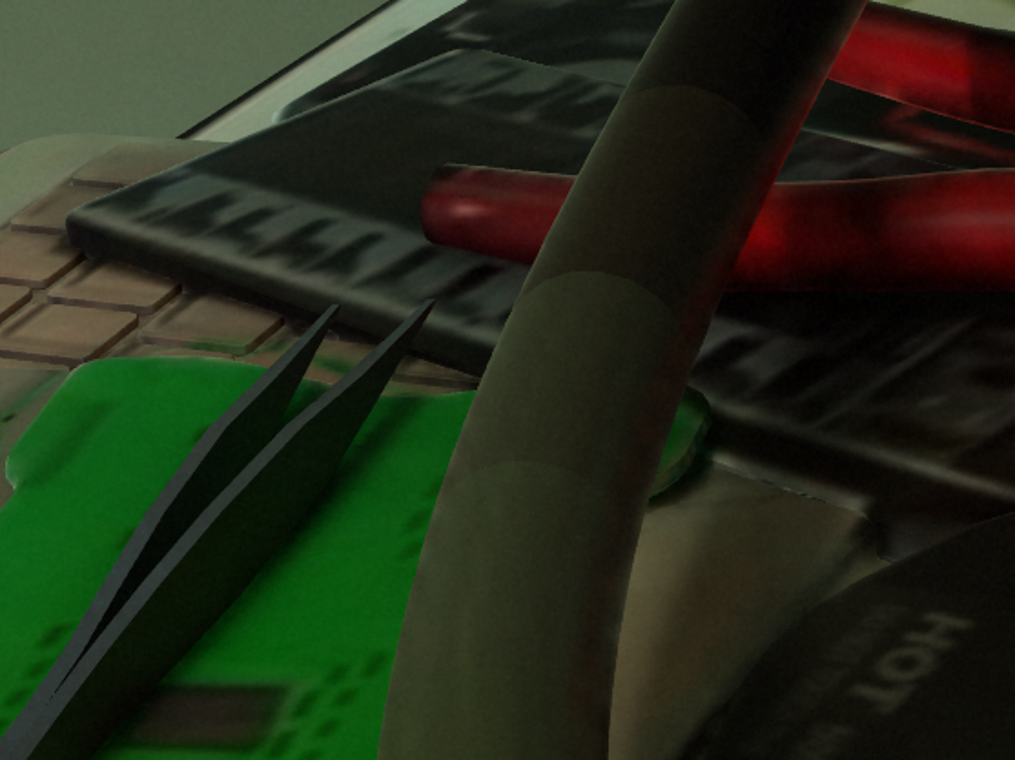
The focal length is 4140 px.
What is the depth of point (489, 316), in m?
0.471
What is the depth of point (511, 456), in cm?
35.2
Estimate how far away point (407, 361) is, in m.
0.466
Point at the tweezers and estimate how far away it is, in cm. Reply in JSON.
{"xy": [113, 657], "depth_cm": 38.1}
